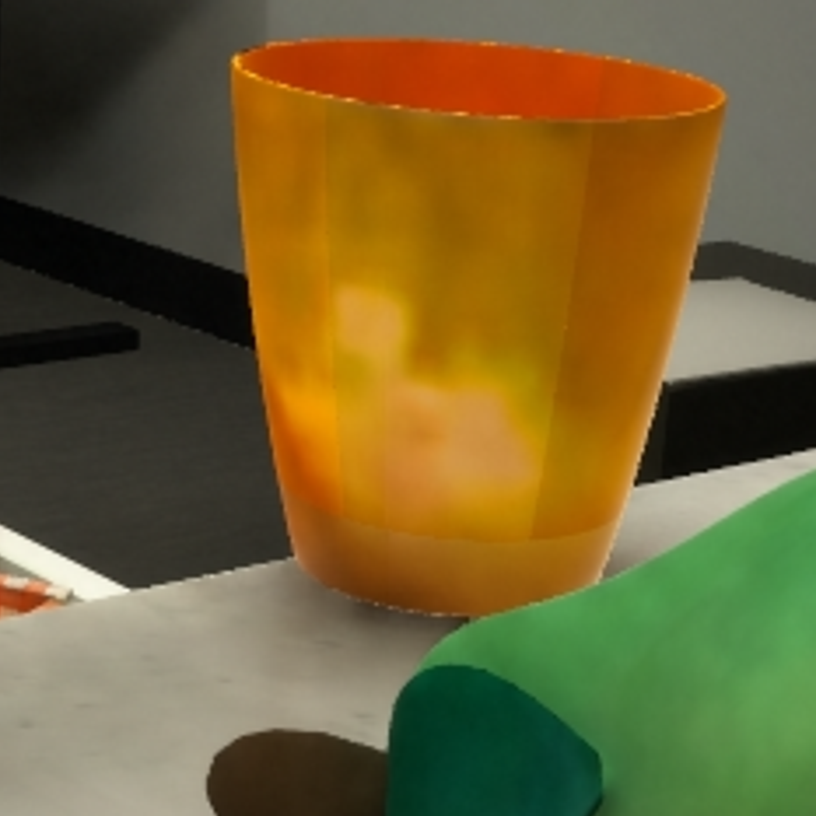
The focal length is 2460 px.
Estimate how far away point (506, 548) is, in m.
0.377
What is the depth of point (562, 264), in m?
0.359
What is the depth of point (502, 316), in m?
0.361
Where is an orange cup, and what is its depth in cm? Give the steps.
Location: (432, 309)
Edge pixels: (255, 327), (675, 327)
Size in pixels = 675 - 255 = 420 px
Physical size ≈ 6.5 cm
Depth = focal length × physical size / size in pixels = 2460 × 6.5 / 420 = 38.1 cm
